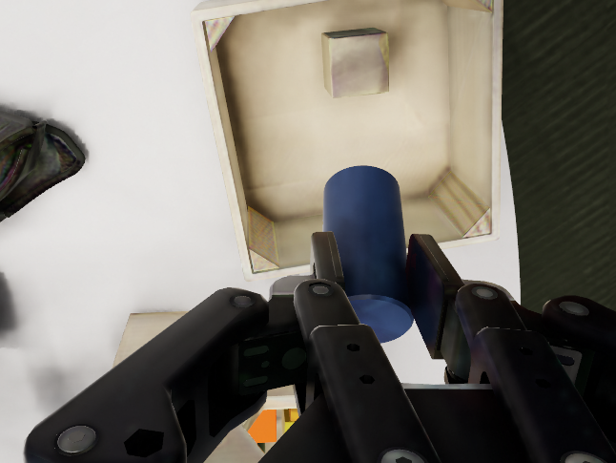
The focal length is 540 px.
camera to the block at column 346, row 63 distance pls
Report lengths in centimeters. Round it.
26 centimeters.
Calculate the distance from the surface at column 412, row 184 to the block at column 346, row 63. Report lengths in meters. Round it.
Just about 0.09 meters.
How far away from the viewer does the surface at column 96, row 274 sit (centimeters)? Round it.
The surface at column 96, row 274 sits about 33 centimeters away.
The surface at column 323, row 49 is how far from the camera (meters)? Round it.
Roughly 0.28 meters.
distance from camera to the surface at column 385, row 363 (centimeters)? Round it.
About 9 centimeters from the camera.
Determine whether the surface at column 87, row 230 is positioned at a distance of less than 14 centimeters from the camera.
No
